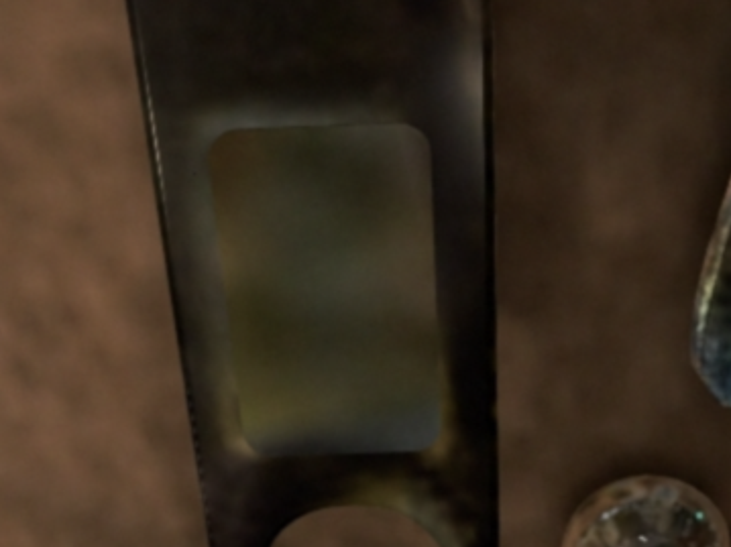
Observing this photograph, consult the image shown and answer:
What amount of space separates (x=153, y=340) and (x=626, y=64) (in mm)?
55

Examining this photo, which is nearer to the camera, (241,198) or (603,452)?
(241,198)

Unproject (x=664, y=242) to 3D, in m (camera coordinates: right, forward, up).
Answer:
(0.030, 0.116, 0.003)

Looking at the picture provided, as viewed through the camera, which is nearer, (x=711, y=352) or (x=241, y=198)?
(x=241, y=198)

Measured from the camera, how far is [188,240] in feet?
0.254

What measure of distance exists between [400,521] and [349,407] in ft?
0.176

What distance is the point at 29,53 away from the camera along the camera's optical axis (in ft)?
0.370

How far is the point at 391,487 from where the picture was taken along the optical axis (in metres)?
0.084

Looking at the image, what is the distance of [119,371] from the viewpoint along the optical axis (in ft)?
0.414

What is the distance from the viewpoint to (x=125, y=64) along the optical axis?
113 millimetres

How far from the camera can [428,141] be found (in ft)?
0.242

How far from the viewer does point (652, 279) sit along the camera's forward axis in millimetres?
117

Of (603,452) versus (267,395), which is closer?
(267,395)

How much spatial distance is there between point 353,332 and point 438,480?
1.3 cm

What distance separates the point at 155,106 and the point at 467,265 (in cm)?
2.2

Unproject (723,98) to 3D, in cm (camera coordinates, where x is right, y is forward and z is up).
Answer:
(3.4, 11.0, 1.6)

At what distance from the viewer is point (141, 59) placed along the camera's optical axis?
7.3cm

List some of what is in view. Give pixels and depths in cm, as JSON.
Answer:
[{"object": "black utensil", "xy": [332, 356], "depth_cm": 8.0}, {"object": "glass gem", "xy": [648, 541], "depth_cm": 12.0}]
